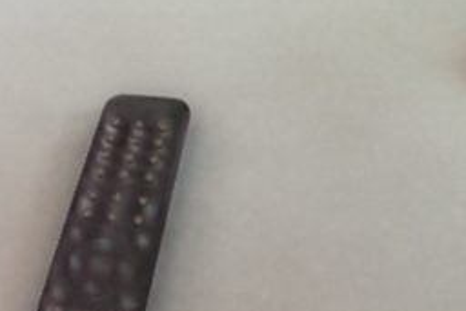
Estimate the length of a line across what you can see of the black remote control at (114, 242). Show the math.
Real span ~ 4.6 cm
Edge pixels: (62, 230), (160, 254)
Apparent span = sqrt((160 - 62)**2 + (254 - 230)**2) = 101 px
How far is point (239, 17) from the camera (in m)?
0.330
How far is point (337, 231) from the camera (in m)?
0.243
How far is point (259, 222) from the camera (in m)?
0.250
